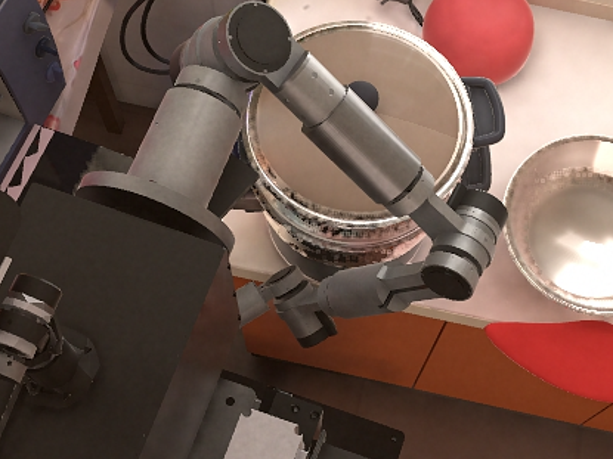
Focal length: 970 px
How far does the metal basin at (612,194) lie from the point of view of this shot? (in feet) 5.0 ft
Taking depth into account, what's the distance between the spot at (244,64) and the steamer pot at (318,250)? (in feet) 1.4 ft
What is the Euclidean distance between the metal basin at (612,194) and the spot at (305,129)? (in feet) 2.4 ft
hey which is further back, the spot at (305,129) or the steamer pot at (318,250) the steamer pot at (318,250)
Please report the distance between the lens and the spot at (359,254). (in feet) 4.2 ft
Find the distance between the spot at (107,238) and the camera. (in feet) 2.7 ft
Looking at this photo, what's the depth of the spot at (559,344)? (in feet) 4.7 ft
